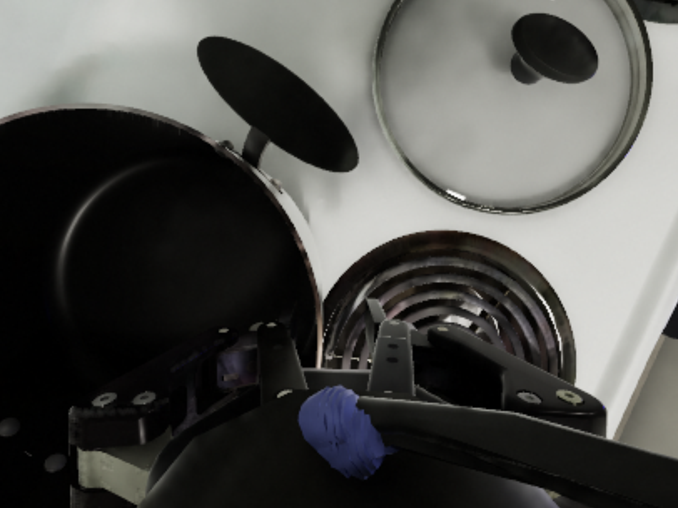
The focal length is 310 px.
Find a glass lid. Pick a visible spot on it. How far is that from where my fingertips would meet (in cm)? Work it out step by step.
Where the fingertips would meet: pixel (332, 318), depth: about 17.7 cm
Glass lid: pixel (500, 71), depth: about 23.7 cm
Ahead = object depth - fingertip depth = 23.7 - 17.7 = 6.0 cm
Right of the fingertips: about 13.0 cm
Down from the fingertips: about -16.7 cm
Straight-line distance = sqrt(ahead^2 + right^2 + down^2) = sqrt(6.0^2 + 13.0^2 + (-16.7)^2) = 22.0 cm
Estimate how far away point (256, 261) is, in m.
0.252
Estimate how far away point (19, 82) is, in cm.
22.8
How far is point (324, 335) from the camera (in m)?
0.266
